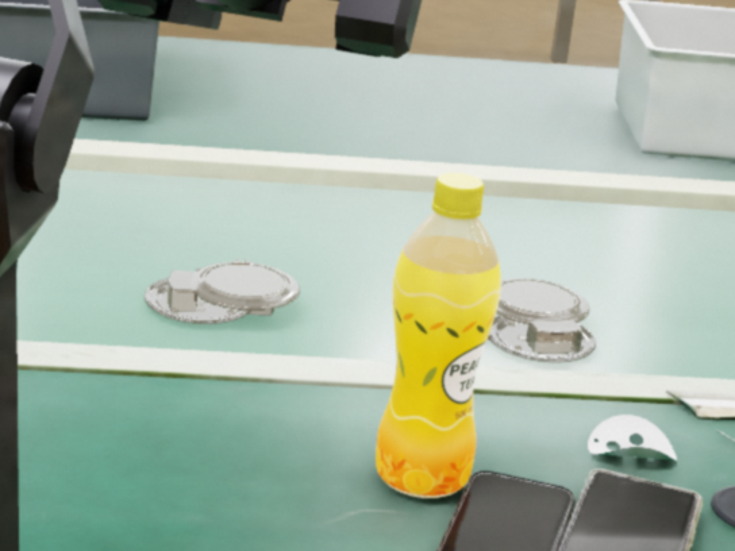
Between the grey-brown metallic component seen at (260,286) and the parts bin seen at (672,91), the one that comes first in depth is the grey-brown metallic component.
The surface at (177,523) lies at roughly 1.13 m from the camera.
The curved white disc seen at (632,424) is at a depth of 1.30 m.
The camera is separated from the black phone seen at (603,539) by 1.15 m.
distance from the grey-brown metallic component seen at (260,286) to the curved white disc seen at (632,424) is roughly 0.33 m
